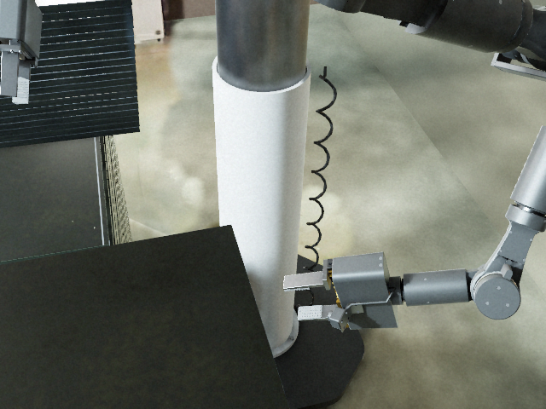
The camera depth at the point at (287,201) is 4 ft.
The point at (322,379) has a depth from the camera of 5 ft.
The point at (276,169) sits 4 ft from the camera.
Of the point at (218,377) and the point at (465,361), the one in front from the camera's view is the point at (218,377).
As far as I can tell, the point at (96,273) is 4 ft from the camera.
The real-world distance between the point at (465,361) and the point at (96,273) is approximately 3 ft.
Taking depth into account, the point at (218,377) and the point at (322,379) are 2 ft apart.
